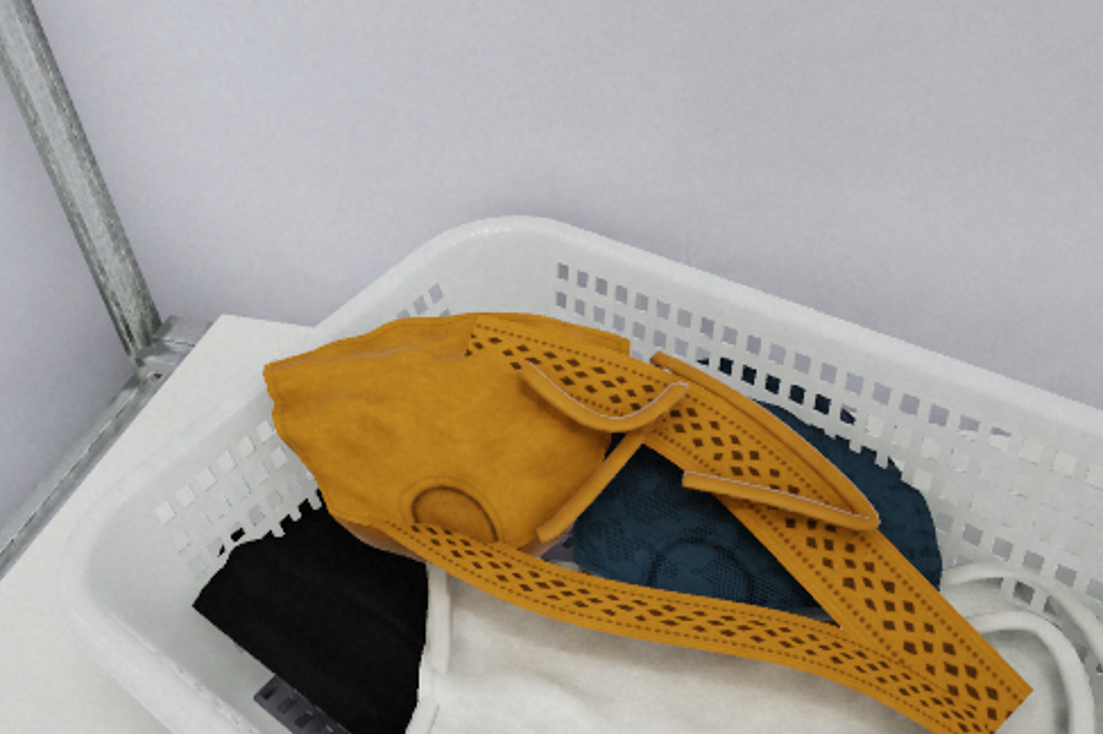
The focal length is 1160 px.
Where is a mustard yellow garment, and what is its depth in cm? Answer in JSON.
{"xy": [467, 476], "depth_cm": 40.0}
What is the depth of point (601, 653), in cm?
38.7
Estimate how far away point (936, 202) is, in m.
0.457
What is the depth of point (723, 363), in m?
0.488
